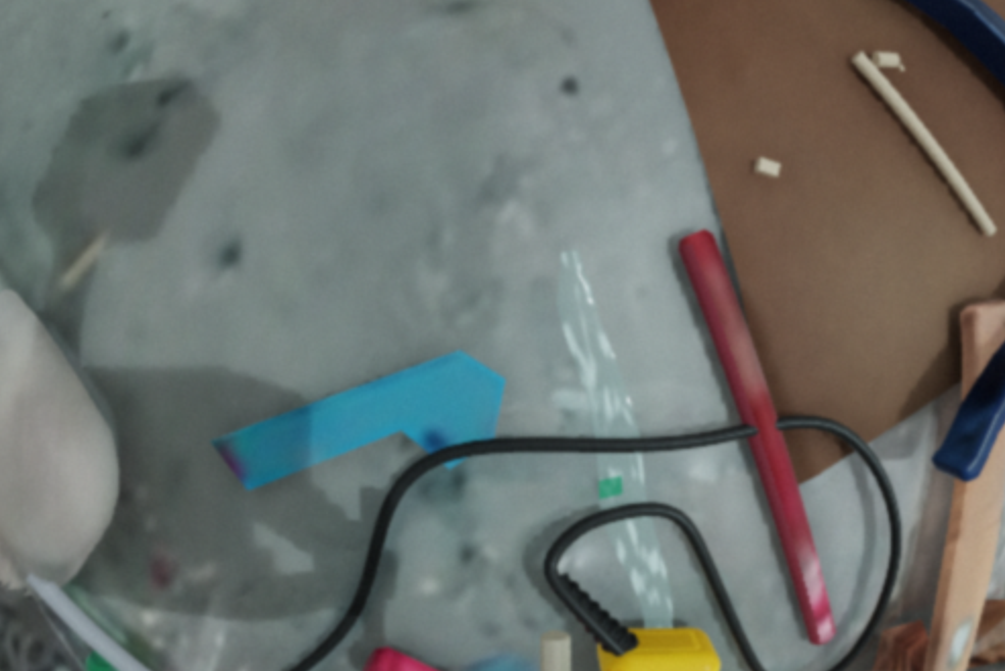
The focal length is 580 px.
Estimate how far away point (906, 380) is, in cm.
15.9
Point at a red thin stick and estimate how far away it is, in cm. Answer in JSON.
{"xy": [724, 323], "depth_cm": 14.2}
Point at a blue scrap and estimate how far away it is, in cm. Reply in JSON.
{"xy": [404, 402], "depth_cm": 13.7}
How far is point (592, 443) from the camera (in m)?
0.14
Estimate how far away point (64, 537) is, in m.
0.11
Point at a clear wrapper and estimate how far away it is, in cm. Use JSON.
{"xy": [577, 308], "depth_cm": 14.2}
